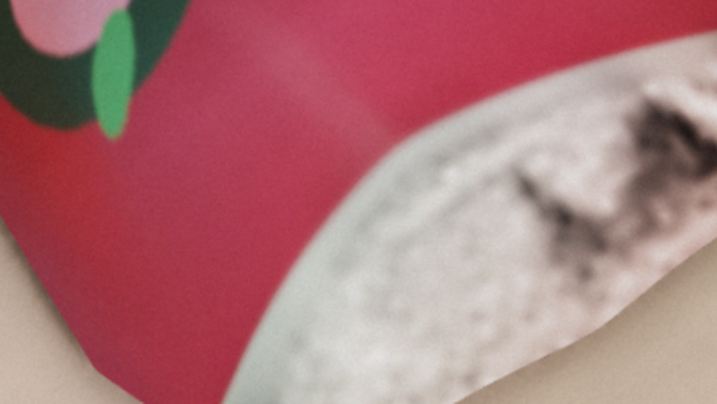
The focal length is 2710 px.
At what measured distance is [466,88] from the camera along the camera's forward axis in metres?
0.305

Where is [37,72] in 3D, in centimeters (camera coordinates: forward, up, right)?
(31.2, 1.5, -3.7)

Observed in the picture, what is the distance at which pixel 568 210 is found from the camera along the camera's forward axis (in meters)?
0.306

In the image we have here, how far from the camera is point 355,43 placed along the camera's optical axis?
30.3 centimetres

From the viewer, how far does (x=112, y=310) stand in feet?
1.020

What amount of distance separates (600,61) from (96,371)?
7.0 cm

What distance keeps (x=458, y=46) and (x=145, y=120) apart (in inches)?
1.42

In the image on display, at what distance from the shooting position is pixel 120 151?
0.306 m

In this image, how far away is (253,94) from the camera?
0.302 m

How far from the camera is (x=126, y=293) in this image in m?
0.310

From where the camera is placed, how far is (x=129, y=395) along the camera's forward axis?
12.68 inches

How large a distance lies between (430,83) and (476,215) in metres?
0.016

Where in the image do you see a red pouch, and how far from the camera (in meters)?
(320, 137), 0.302 meters

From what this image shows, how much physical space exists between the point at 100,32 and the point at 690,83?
6.8 centimetres

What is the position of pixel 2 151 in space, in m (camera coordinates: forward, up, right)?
(0.316, 0.006, -0.041)
